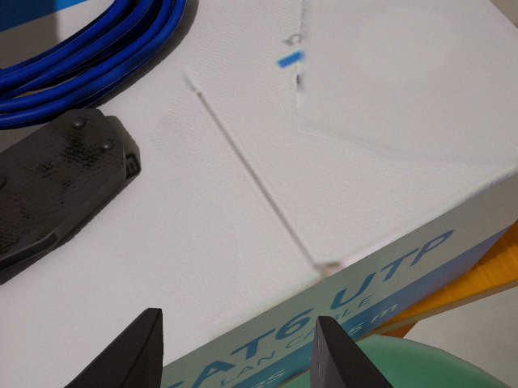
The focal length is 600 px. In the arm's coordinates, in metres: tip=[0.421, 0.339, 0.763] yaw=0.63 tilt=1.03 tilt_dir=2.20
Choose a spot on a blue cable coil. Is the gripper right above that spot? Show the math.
Blue cable coil: pixel (104, 47)
Spot straight below the gripper: below the picture
Error right in the picture: about -0.080 m
Error up in the picture: about 0.196 m
Picture right, in the arm's axes = (cos(yaw), sin(yaw)) = (cos(0.63), sin(0.63)) = (0.808, 0.589)
Picture up, in the arm's axes = (-sin(yaw), cos(yaw)) = (-0.589, 0.808)
Move = error right * picture right + error up * picture up = -0.080 * (0.808, 0.589) + 0.196 * (-0.589, 0.808) = (-0.180, 0.111) m
New position = tip + move = (0.421, 0.339) + (-0.180, 0.111) = (0.241, 0.450) m
Length of the move = sqrt((-0.180)^2 + 0.111^2) = 0.211 m
Lined up (within 0.02 m)? 0.211 >= 0.02, so no
